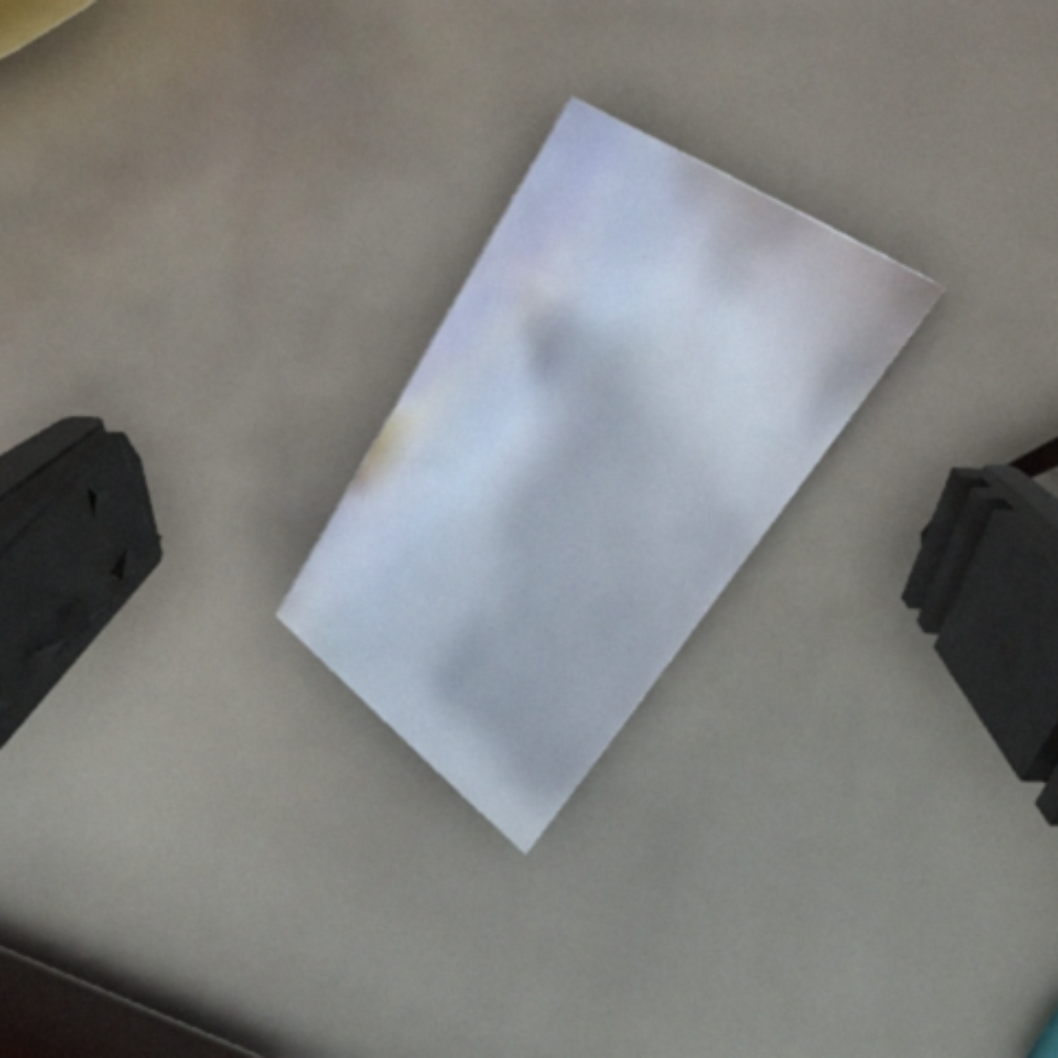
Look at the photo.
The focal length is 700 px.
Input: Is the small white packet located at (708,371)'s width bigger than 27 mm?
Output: yes
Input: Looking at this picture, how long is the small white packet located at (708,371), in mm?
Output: 76 mm
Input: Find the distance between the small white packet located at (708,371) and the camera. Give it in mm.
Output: 80 mm
